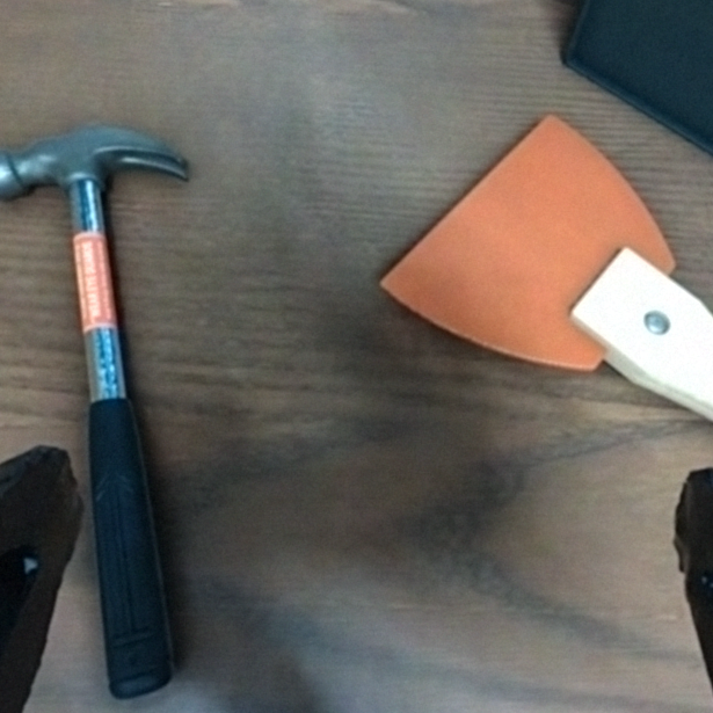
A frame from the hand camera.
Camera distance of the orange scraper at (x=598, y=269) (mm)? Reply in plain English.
Its depth is about 208 millimetres.
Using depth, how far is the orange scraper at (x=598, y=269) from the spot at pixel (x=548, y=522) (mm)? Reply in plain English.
I get 86 millimetres.
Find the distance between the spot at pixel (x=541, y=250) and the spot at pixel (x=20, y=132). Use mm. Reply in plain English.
Around 196 millimetres, point to point.
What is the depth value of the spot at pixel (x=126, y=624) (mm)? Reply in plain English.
It's 170 millimetres away.
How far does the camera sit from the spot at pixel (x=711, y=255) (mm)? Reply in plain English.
It's about 225 millimetres away.
